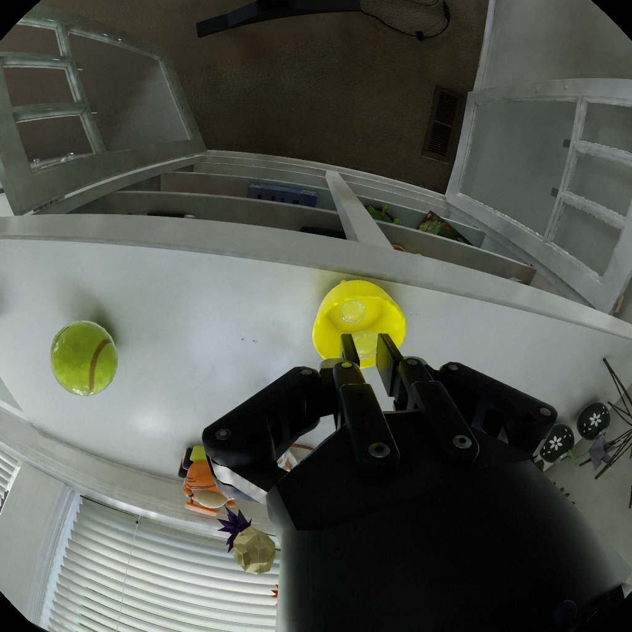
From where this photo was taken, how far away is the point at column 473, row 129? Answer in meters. 0.82 m
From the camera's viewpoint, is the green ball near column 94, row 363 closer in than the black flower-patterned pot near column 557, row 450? yes
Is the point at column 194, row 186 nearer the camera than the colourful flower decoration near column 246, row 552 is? no
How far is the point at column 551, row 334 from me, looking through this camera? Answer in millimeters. 225 mm
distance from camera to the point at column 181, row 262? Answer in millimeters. 182 mm
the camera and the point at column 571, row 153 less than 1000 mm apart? yes
